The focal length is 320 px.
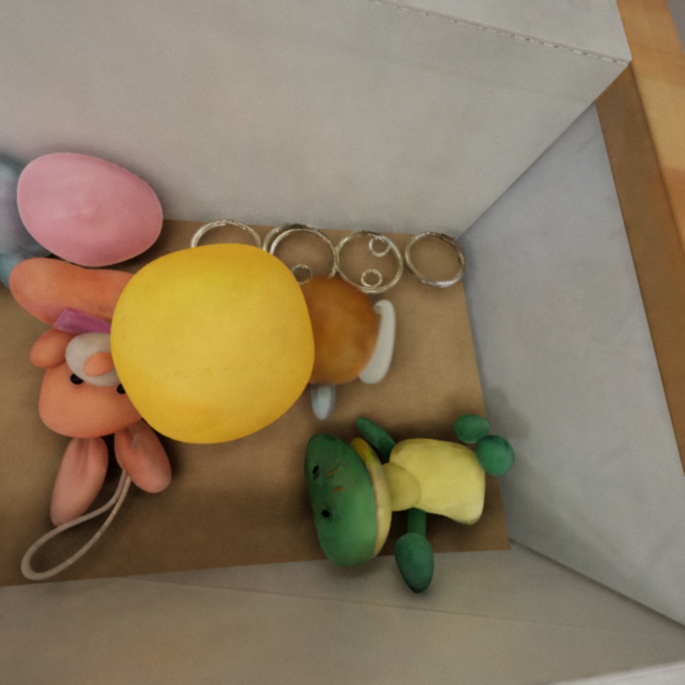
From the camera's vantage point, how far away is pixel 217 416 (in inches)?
3.12

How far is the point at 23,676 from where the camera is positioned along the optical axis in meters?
0.064

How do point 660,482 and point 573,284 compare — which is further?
point 573,284

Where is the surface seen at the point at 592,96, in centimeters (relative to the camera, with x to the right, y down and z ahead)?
(8.0, -7.9, 10.3)

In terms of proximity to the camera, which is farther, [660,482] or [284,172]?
[284,172]

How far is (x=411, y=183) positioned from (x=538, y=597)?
0.152 m

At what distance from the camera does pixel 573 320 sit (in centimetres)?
11.0

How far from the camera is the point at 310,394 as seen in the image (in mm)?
138

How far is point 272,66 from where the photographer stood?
3.70 inches

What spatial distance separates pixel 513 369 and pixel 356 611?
0.345 ft

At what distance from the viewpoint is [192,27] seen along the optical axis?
0.085 m

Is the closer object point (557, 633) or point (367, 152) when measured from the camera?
point (557, 633)

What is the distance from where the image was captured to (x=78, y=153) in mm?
123

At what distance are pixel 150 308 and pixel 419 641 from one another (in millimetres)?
97

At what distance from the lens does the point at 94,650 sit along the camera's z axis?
0.233 feet

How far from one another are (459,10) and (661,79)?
0.064 metres

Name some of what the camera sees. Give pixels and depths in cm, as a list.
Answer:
- salmon pink toy [95, 405]: 10.1 cm
- key ring [276, 231]: 16.3 cm
- plush frog [369, 494]: 10.1 cm

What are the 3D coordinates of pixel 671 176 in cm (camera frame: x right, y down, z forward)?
(8.6, -4.4, 8.4)
